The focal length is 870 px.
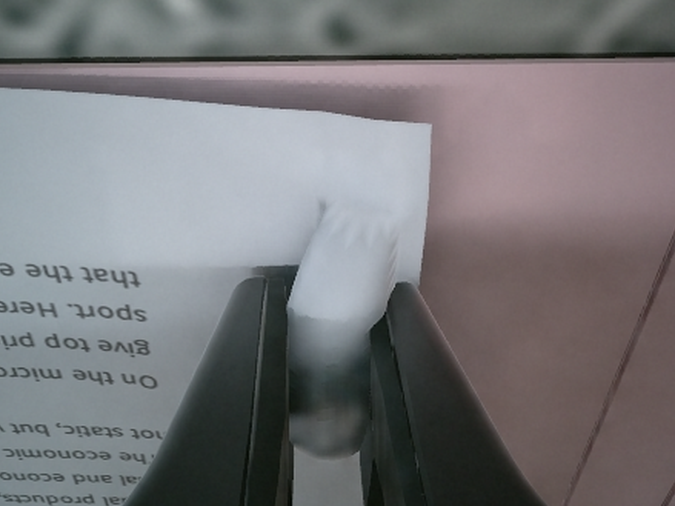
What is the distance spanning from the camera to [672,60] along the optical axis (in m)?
0.092

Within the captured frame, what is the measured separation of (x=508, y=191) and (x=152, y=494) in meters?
0.060

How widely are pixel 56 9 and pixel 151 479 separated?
0.167 ft

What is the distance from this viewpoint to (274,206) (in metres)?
0.089

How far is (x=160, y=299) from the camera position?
10.3cm

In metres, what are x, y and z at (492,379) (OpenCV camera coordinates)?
(0.023, 0.019, 0.131)

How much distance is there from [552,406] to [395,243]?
6.4 centimetres

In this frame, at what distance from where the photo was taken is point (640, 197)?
0.106 m

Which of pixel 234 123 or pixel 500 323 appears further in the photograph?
pixel 500 323

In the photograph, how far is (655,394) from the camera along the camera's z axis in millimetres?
136

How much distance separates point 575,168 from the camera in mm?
102

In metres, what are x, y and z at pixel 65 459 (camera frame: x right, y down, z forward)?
(-0.041, 0.031, 0.130)

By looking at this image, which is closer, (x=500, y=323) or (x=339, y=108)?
(x=339, y=108)

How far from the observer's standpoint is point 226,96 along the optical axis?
0.092m

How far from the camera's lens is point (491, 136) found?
0.321 feet

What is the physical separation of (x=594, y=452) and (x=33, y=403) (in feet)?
0.297

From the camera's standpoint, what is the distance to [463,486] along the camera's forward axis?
0.061m

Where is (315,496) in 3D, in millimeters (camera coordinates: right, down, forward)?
(-3, 38, 135)

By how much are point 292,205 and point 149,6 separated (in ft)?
0.082
